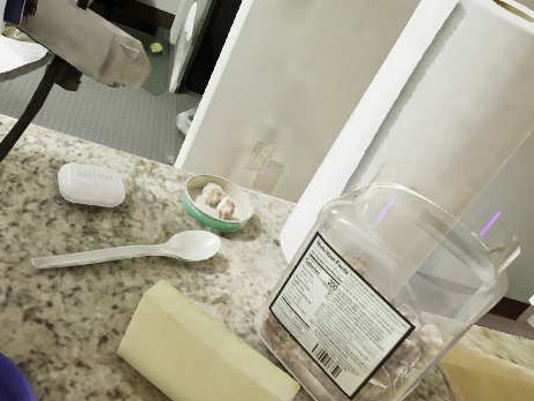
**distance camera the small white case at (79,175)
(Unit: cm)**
52.6

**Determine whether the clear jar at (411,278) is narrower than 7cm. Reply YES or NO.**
NO

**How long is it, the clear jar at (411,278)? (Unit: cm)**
19.8

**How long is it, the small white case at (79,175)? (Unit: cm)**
5.8

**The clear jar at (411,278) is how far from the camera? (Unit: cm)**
37.7

